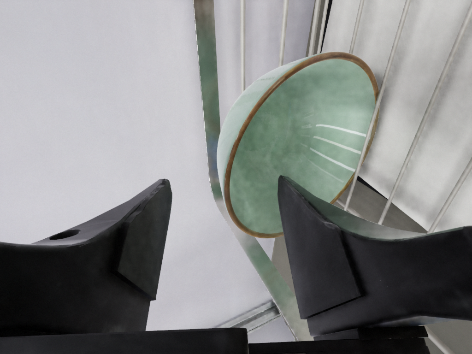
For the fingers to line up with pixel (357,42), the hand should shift ten centimetres right.
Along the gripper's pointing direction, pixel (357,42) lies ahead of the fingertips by ten centimetres.
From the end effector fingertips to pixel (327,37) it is fifteen centimetres.
